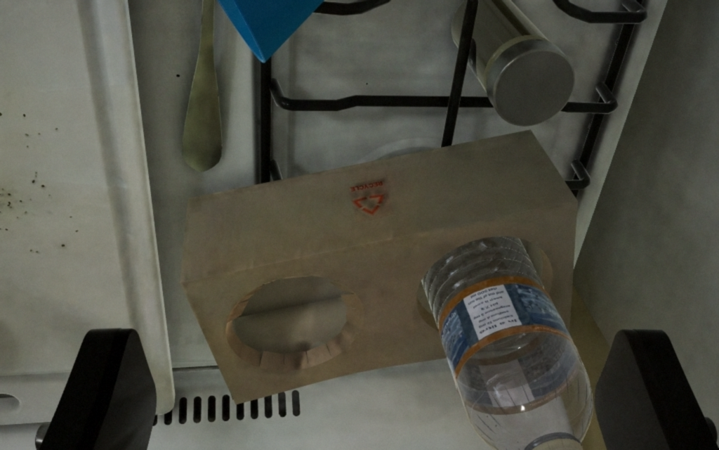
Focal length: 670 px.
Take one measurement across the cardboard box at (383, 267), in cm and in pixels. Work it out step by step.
Physical span ≈ 12.9 cm
Endpoints: (362, 163), (403, 364)
Apparent span = √((403 − 362)² + (364 − 163)²) = 205 px
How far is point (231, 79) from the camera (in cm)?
39.7
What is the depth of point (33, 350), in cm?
44.6
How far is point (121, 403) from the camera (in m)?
0.101
